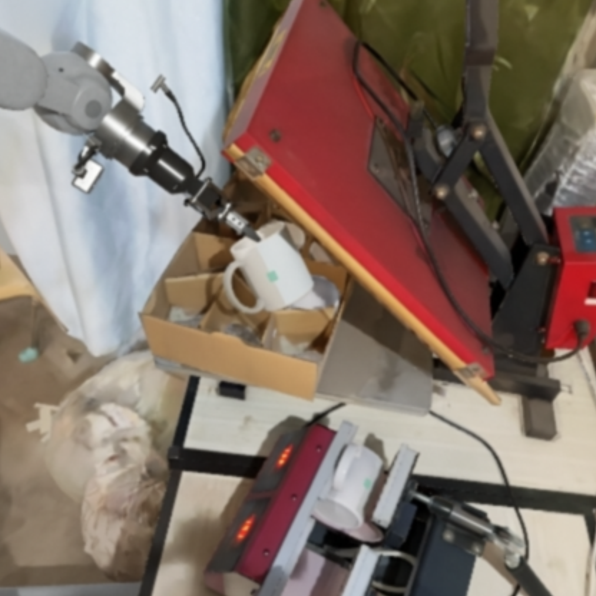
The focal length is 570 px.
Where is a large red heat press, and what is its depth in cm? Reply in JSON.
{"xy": [310, 115], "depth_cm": 67.4}
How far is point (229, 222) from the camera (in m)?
0.79
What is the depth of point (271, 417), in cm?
101.2
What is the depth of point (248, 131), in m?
0.56
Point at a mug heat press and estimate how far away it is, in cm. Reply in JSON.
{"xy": [277, 522], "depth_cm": 73.9}
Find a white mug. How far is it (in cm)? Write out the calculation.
Location: (261, 264)
Opposite edges: (225, 292), (300, 254)
Apparent size = sqrt((300 - 225)^2 + (292 - 254)^2) = 84 px
Actual size ≈ 11.7 cm
Depth = focal length * actual size / apparent size = 570 * 11.7 / 84 = 79.4 cm
